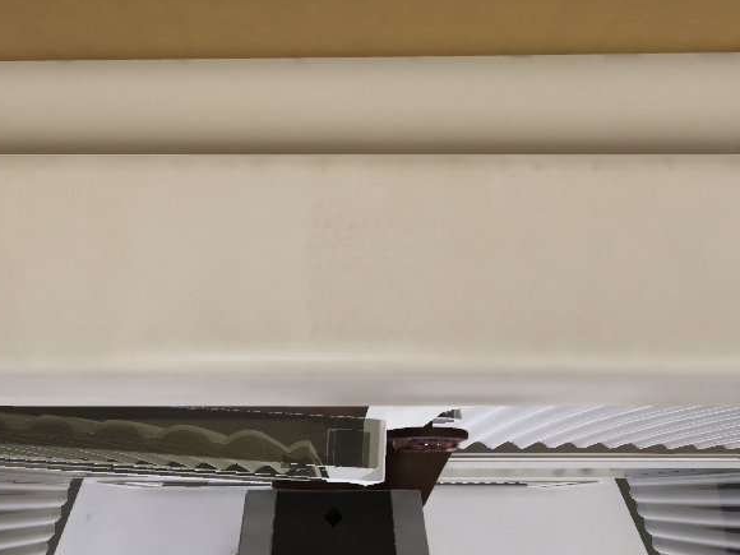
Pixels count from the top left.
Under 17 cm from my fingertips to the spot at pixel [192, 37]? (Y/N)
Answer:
Y
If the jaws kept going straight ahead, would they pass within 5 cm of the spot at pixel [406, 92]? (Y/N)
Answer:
N
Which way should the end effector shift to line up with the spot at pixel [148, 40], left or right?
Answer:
left
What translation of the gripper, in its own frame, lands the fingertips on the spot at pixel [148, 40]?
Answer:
left by 2.6 cm / up by 8.0 cm / forward by 0.6 cm
